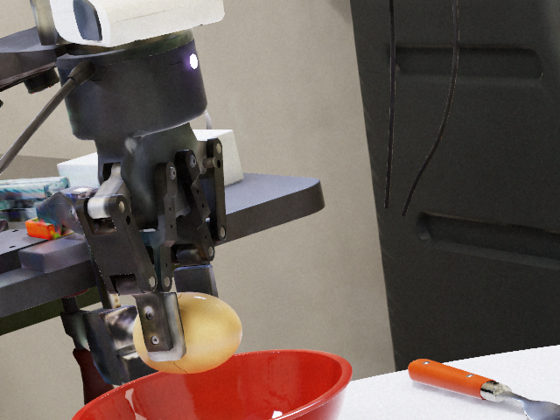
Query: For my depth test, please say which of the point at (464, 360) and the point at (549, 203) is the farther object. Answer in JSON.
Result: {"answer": "point at (549, 203)"}
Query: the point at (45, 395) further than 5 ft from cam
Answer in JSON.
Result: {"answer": true}
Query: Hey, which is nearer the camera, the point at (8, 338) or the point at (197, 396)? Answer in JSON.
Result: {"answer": "point at (197, 396)"}
